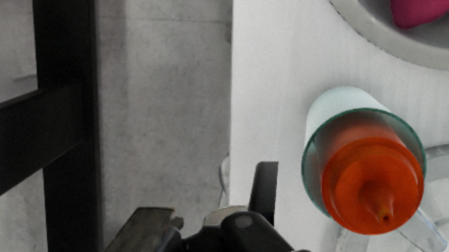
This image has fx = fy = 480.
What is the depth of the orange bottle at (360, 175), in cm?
16.0
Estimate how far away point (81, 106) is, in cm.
61.2
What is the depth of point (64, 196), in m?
0.636
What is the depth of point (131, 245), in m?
0.099
